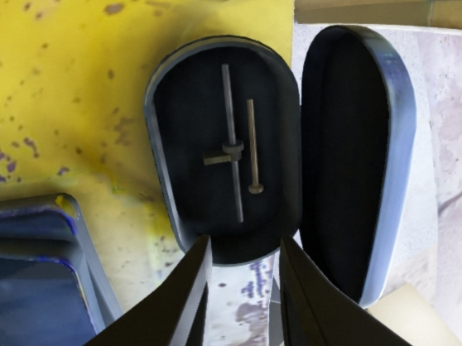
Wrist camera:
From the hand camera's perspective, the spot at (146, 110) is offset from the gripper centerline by 3.8 cm up.
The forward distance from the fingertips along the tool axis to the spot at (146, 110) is 2.7 cm.
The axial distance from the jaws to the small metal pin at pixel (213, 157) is 5.0 cm.
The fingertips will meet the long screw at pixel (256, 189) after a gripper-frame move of 0.5 cm to the right, 1.3 cm down and 5.2 cm forward.
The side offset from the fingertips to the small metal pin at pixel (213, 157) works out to 1.4 cm to the left.
